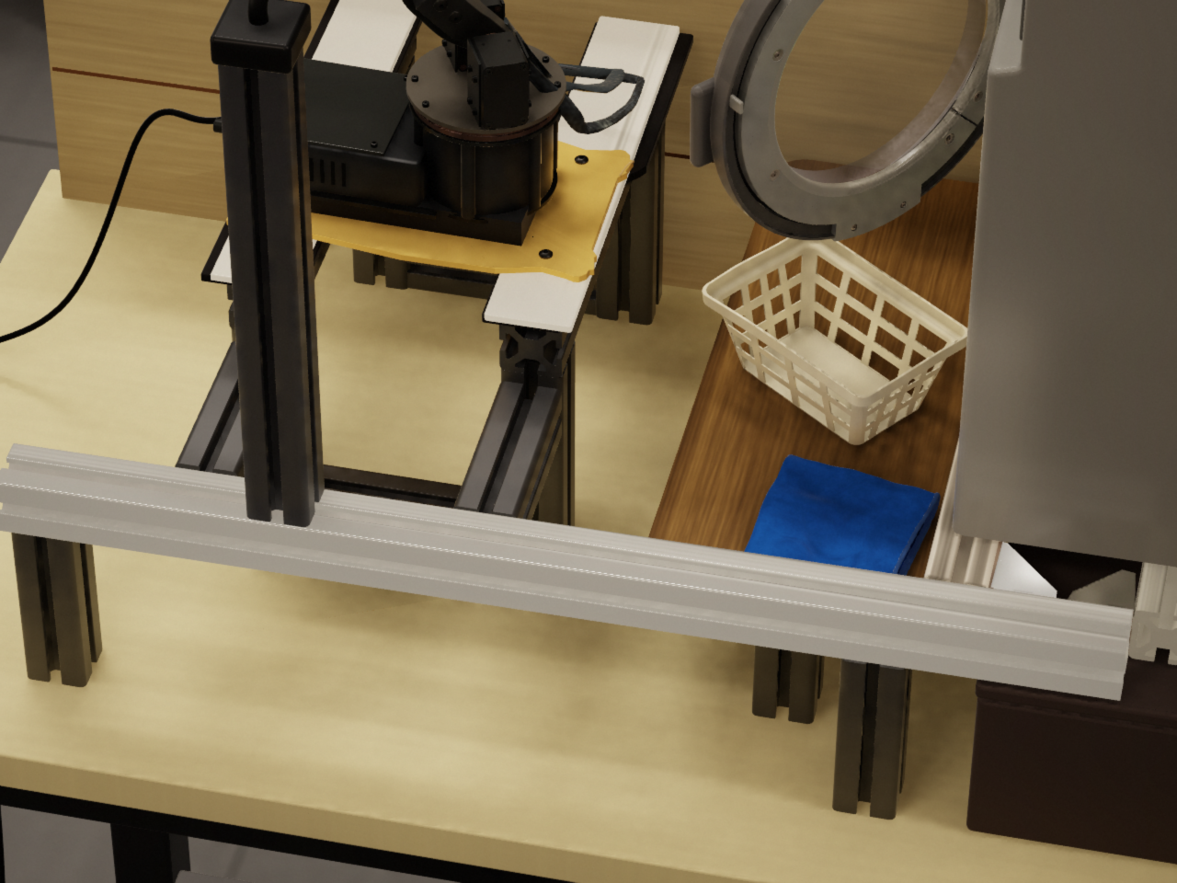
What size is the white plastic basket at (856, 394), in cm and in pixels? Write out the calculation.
True size ≈ 14.7 cm
Opposite edges: (736, 264), (924, 397)
Size in the image = √((924 - 736)² + (397 - 264)²) = 230 px
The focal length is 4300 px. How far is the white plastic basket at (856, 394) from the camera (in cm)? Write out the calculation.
Distance from the camera = focal length × true size / size in the image = 4300 × 14.7 / 230 = 274.8 cm
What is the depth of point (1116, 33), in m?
2.317
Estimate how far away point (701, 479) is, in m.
2.671
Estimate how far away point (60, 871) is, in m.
3.607
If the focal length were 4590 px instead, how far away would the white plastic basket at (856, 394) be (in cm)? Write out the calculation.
Distance from the camera = focal length × true size / size in the image = 4590 × 14.7 / 230 = 293.4 cm
